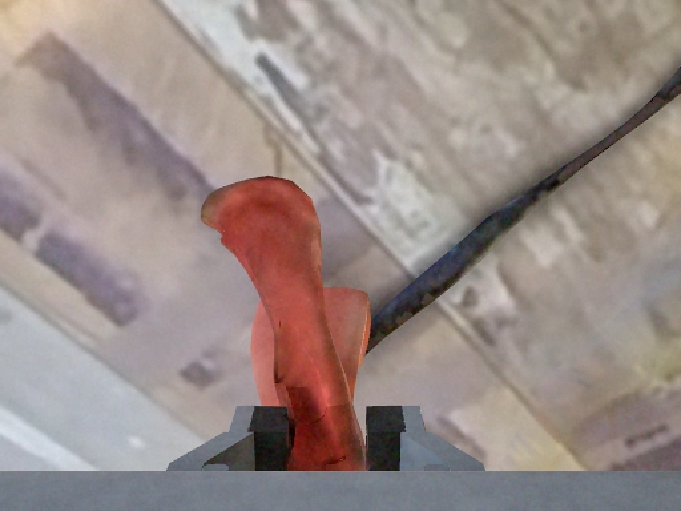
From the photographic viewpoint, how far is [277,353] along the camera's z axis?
0.206 meters

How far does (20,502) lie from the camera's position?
0.137 m

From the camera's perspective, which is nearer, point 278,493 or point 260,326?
point 278,493

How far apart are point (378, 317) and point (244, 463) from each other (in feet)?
0.705

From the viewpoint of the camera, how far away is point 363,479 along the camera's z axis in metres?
0.145

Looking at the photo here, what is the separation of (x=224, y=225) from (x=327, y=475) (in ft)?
0.291

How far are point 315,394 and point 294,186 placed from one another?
6.3 cm

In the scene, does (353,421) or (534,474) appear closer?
(534,474)

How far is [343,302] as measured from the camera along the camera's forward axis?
0.338 metres

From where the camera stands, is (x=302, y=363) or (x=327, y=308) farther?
(x=327, y=308)

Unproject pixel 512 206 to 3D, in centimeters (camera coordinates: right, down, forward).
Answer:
(8.2, -2.3, 34.8)

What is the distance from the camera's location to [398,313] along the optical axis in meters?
0.384

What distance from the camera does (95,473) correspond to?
0.487 feet

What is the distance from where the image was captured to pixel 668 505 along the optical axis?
0.449 ft

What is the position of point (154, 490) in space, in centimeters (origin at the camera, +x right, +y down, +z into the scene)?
(-3.6, 4.5, 14.1)

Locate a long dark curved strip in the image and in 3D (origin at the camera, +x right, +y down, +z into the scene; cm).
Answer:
(393,317), at (2.8, 3.3, 38.6)

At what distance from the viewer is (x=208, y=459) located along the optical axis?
6.57 inches

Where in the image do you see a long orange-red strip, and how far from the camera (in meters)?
(262,216), 0.210 meters

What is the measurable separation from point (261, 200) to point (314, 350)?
0.160ft
